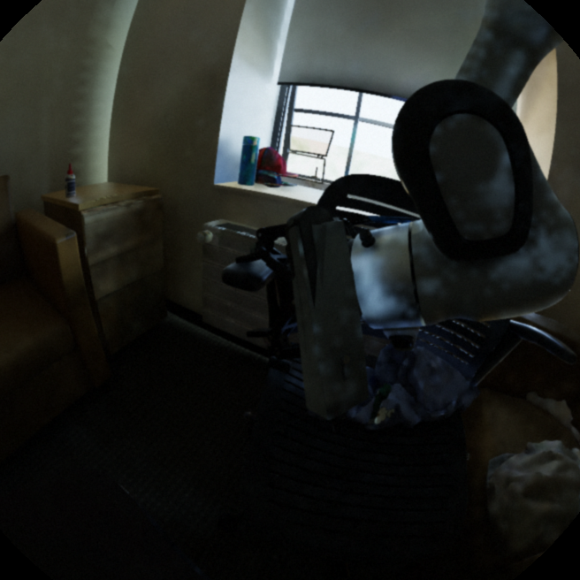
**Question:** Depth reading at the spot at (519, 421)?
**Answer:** 456 mm

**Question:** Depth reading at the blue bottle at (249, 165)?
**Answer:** 991 mm

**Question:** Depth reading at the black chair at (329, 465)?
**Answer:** 383 mm

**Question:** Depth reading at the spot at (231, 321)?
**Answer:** 1018 mm

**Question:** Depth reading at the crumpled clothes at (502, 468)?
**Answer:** 310 mm

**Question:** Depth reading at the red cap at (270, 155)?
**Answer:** 1004 mm

